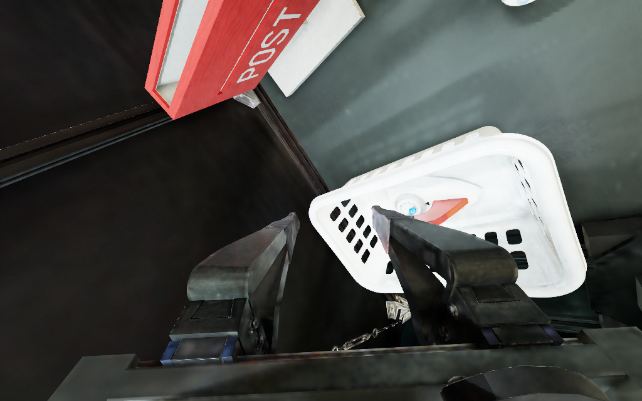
What's the camera depth reading for the white plastic basket located at x=496, y=149?
Options: 272 mm | 128 mm | 88 mm | 187 mm
187 mm
Gripper needs to go left or right to reach the white plastic basket located at x=496, y=149?
Options: left | right
right
How close are the fingertips to pixel x=454, y=205, distance-wise?
Options: 364 mm | 582 mm | 228 mm
228 mm
Relative to my gripper, is pixel x=87, y=205 on the left or the right?
Options: right | left
left
